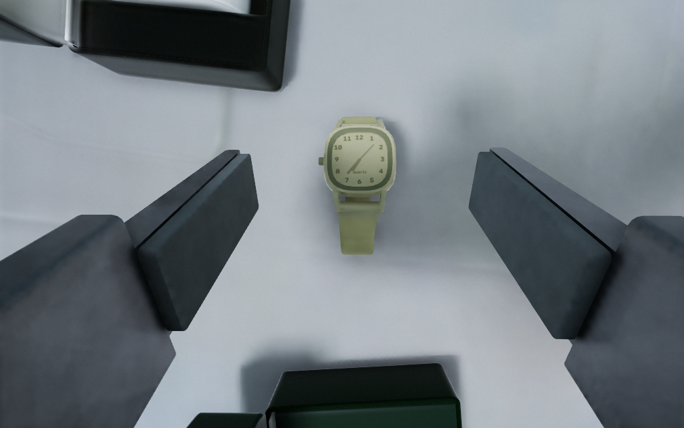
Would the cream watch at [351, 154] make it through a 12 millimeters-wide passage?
No.
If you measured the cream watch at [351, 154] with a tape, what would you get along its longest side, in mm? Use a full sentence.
The longest side of the cream watch at [351, 154] is approximately 70 millimeters.
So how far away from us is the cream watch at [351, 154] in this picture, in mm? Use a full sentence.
The cream watch at [351, 154] is at a depth of 150 millimeters.
